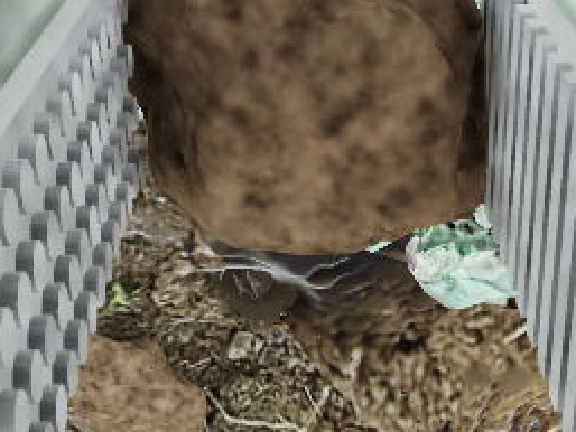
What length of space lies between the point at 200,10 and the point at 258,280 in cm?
23.7

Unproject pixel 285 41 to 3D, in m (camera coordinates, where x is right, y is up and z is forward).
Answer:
(0.000, 0.015, 0.093)

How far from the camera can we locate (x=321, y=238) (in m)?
0.099

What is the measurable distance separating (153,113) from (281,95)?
0.056ft

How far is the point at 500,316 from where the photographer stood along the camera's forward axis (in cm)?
31.9

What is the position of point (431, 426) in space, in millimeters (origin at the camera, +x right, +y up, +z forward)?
(42, -62, 320)

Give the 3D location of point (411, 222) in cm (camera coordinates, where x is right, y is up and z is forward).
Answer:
(1.1, -0.1, 9.7)

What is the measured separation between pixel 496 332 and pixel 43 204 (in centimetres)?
26.3

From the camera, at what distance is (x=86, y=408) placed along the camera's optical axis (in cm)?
30.1

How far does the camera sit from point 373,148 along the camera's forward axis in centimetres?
9.4

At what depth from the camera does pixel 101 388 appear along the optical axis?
29.4 centimetres

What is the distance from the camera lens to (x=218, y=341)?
33.4 centimetres

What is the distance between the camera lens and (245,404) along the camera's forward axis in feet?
1.075

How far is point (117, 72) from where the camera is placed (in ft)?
0.310

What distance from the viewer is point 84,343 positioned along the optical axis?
0.077m
